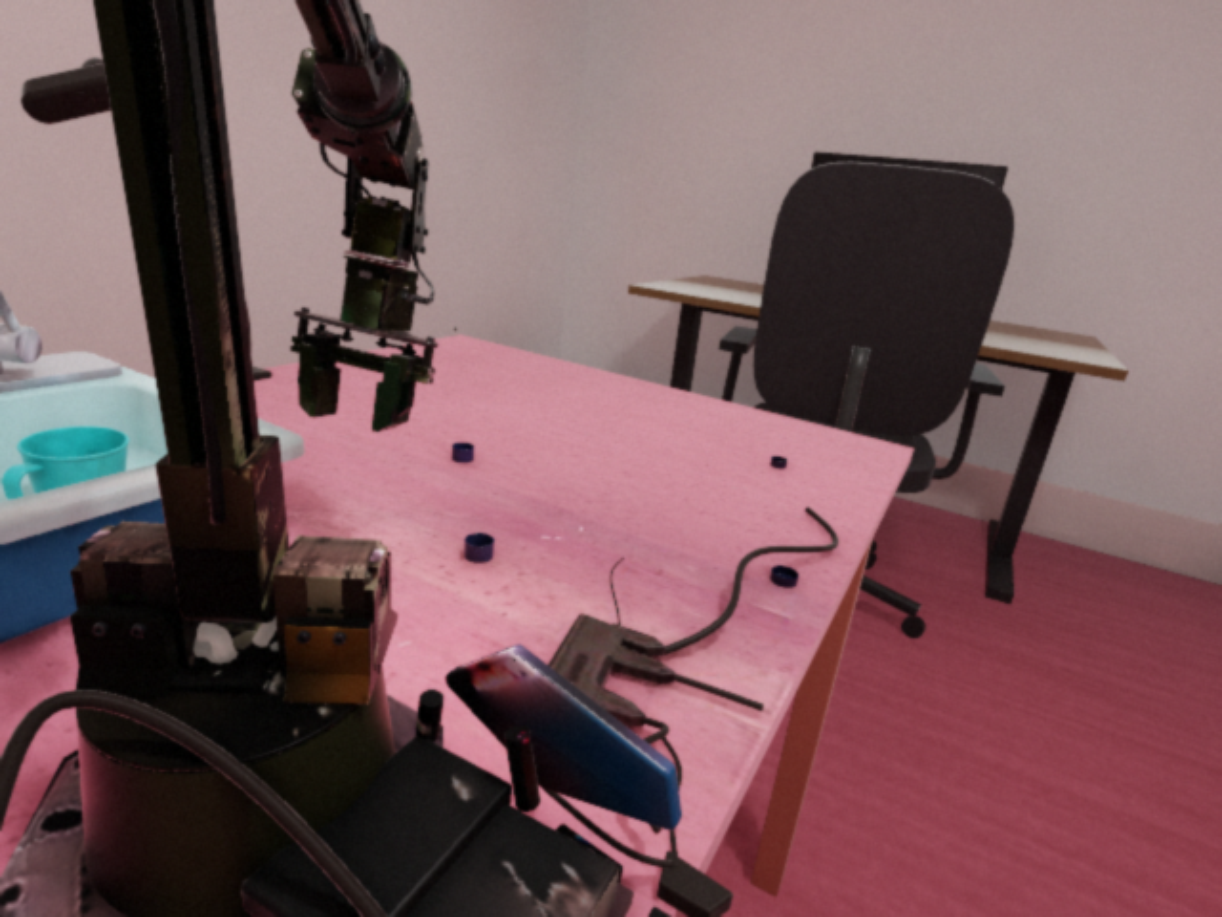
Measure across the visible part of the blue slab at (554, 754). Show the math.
Physical size ≈ 10.0 cm
Endpoints: (450, 672), (640, 821)
Size in pixels = √((640 − 450)² + (821 − 672)²) = 241 px
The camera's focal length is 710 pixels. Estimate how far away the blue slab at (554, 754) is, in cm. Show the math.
Distance = focal length × physical size / size in pixels = 710 × 10.0 / 241 = 29.5 cm
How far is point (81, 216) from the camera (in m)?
1.537
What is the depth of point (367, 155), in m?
0.410
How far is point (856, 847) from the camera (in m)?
1.217
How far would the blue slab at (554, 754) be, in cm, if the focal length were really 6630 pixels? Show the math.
Distance = focal length × physical size / size in pixels = 6630 × 10.0 / 241 = 275.1 cm
